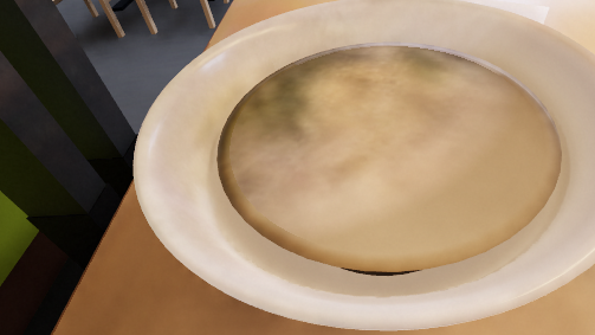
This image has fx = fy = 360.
- I'd like to know the distance between the surface at column 457, row 162 and the white bowl located at column 458, row 129. In centimetres, please. Roughly is fine.
= 2
- Distance, the surface at column 476, row 88 to the surface at column 341, row 265? In centimetres, please. Roughly is fine.
= 11
- For this image, determine the depth of the white bowl located at column 458, row 129. In centimetres, please. Roughly is fine.
= 15
- Camera distance of the surface at column 476, row 88? In centimetres, please. Roughly is fine.
= 17
